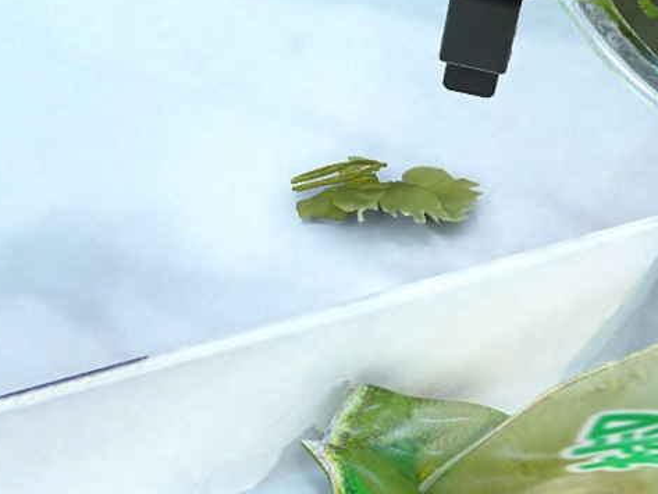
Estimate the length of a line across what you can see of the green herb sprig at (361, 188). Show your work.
Real size ≈ 8.2 cm
Edge pixels: (296, 185), (478, 195)
Apparent size = sqrt((478 - 296)^2 + (195 - 185)^2) = 182 px
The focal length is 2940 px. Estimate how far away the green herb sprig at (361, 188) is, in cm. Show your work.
Depth = focal length * real size / apparent size = 2940 * 8.2 / 182 = 132.5 cm
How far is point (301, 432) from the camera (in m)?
1.23
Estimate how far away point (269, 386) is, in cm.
121.4
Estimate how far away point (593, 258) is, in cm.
123.6
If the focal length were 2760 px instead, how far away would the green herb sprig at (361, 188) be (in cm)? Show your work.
Depth = focal length * real size / apparent size = 2760 * 8.2 / 182 = 124.4 cm
